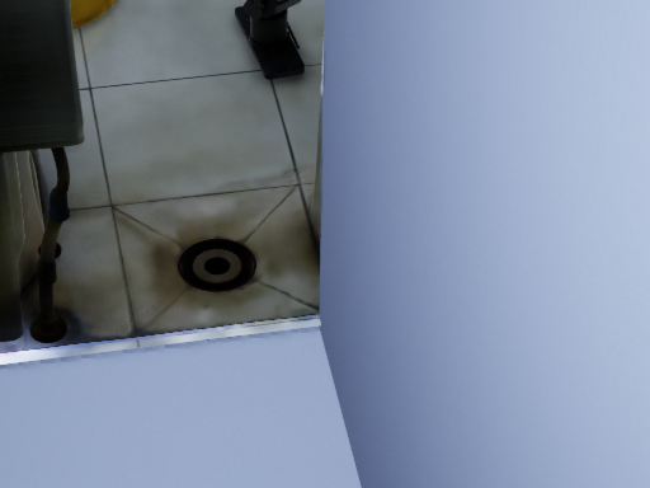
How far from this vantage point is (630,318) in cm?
150.0

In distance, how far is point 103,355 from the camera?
304.4cm

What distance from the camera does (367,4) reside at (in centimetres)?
239.5

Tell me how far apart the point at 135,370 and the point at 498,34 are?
1349mm

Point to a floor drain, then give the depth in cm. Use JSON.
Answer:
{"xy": [220, 276], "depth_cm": 315.4}

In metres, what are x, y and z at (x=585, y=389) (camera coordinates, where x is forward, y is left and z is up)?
(1.642, -0.204, -0.114)

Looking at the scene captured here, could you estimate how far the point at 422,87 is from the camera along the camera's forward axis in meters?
2.141

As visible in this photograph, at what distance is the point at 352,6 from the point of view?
8.194 feet

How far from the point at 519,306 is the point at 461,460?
0.373 meters

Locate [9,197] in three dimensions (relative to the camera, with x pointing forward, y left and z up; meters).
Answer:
(2.871, 0.432, 0.063)

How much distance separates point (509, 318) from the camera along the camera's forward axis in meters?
1.872

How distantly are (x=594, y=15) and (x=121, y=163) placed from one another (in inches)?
74.93

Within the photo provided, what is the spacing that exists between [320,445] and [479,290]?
3.207ft

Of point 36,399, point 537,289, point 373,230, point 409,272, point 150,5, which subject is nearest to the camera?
point 537,289

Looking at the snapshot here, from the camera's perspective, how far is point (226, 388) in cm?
299.9

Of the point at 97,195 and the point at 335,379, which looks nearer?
the point at 335,379

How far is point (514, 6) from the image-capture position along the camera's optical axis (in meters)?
1.726

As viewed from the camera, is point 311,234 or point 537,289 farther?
point 311,234
